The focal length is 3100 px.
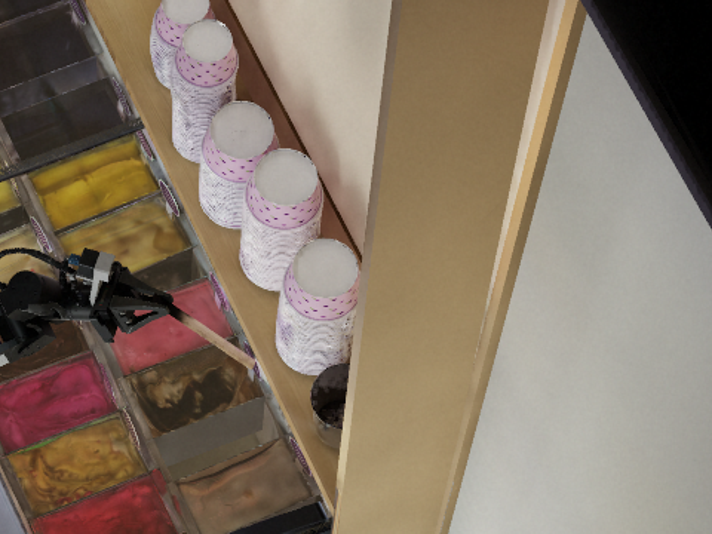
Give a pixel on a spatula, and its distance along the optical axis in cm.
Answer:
(198, 327), 439.0 cm

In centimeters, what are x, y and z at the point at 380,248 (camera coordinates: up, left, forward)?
(2.2, -3.0, 373.7)

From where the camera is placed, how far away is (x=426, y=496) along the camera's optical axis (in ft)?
15.364

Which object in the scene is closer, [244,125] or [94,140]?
[244,125]

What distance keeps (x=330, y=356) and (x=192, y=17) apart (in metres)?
0.561

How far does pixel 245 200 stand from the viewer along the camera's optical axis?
4.550 metres

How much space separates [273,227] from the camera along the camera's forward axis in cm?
453.4

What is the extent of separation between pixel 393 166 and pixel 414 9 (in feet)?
1.196

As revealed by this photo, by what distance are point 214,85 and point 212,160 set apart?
0.114 metres

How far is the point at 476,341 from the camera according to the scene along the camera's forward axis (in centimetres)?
418.4

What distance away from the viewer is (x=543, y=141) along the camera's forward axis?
3628 millimetres

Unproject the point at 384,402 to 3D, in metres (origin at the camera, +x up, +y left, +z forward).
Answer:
(-0.185, -0.039, 4.229)

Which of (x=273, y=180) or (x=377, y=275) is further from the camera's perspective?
(x=273, y=180)

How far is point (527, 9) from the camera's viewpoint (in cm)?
333.5

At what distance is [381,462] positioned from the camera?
4445 millimetres

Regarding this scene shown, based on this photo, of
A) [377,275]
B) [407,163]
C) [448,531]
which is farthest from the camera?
[448,531]

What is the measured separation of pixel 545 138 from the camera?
362.2 centimetres
